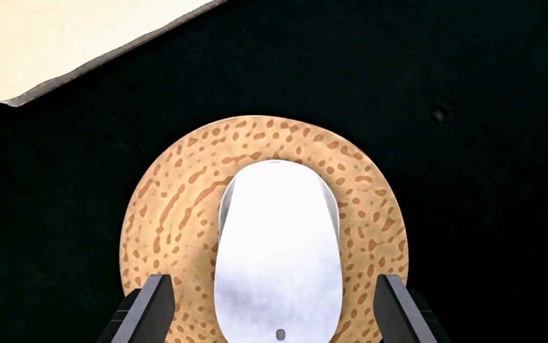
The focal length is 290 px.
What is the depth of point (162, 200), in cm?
15.3
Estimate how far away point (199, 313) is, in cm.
15.6
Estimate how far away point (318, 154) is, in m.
0.151
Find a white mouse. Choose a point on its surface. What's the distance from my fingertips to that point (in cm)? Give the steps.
Where the fingertips would meet: pixel (274, 281), depth ≈ 12.5 cm
White mouse: pixel (278, 236), depth ≈ 11.9 cm
Forward = object depth − fingertip depth = 11.9 − 12.5 = -0.6 cm
Right of the fingertips ≈ 0.2 cm
Down from the fingertips ≈ -2.1 cm
Total distance = √(forward² + right² + down²) = √((-0.6)² + 0.2² + (-2.1)²) = 2.2 cm
